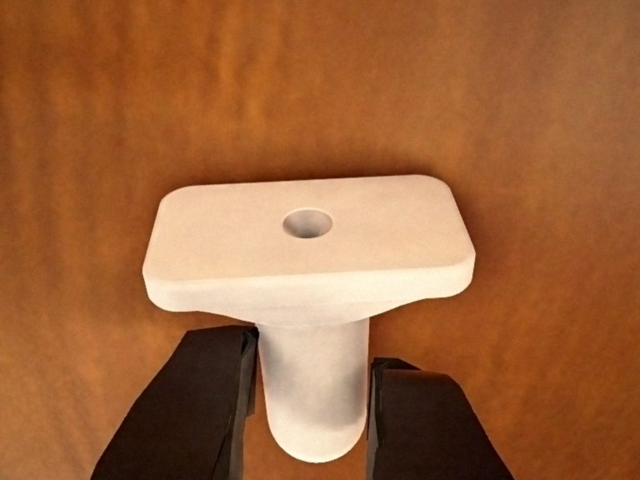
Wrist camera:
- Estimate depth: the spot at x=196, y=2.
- Depth: 94 millimetres.
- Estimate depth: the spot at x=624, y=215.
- Depth: 113 millimetres.
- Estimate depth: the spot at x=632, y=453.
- Depth: 147 millimetres.
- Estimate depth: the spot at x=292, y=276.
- Depth: 86 millimetres.
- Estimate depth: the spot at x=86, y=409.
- Depth: 140 millimetres.
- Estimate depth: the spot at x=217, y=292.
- Depth: 86 millimetres.
